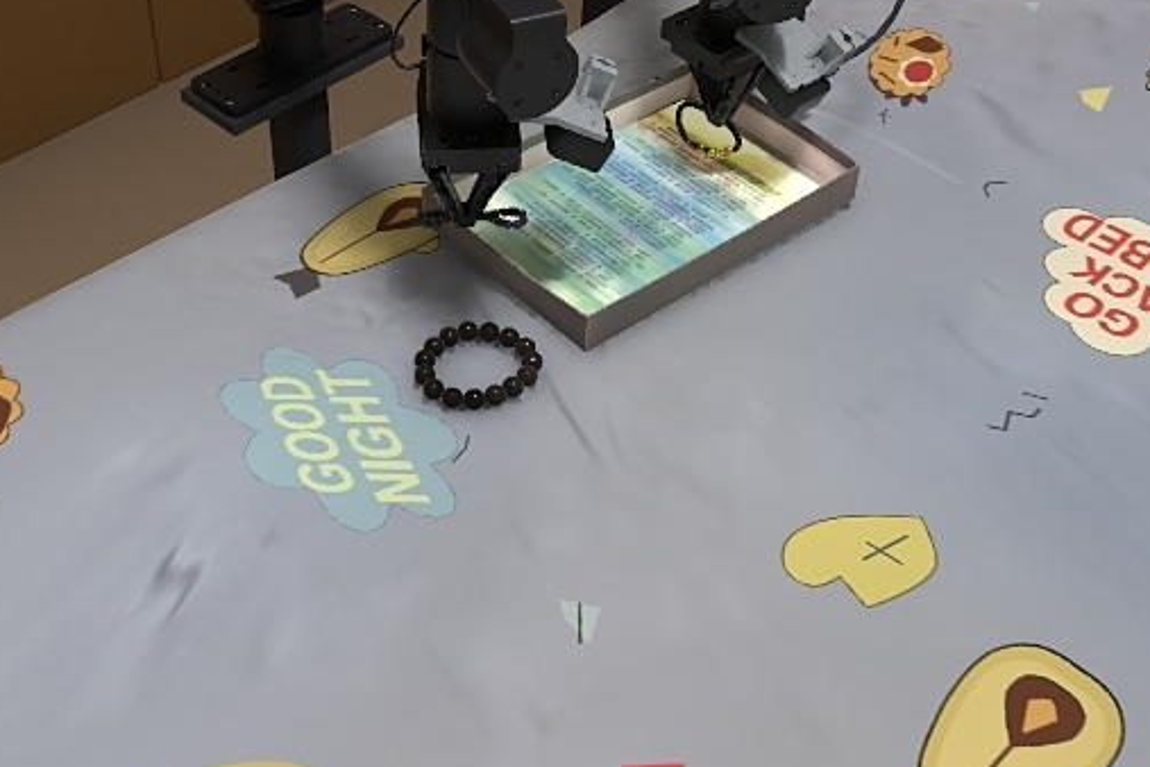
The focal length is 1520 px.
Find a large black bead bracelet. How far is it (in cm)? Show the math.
Location: (450, 400)
Endpoints: (412, 359), (537, 372)
Size in pixels = sqrt((537 - 412)**2 + (372 - 359)**2) = 126 px
Real size ~ 8.8 cm
Distance from the camera = focal length * real size / size in pixels = 1520 * 8.8 / 126 = 106.2 cm
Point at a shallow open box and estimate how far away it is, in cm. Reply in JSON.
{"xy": [801, 141], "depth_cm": 125.7}
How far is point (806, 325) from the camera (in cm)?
113.2
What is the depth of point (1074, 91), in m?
1.341
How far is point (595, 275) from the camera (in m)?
1.158
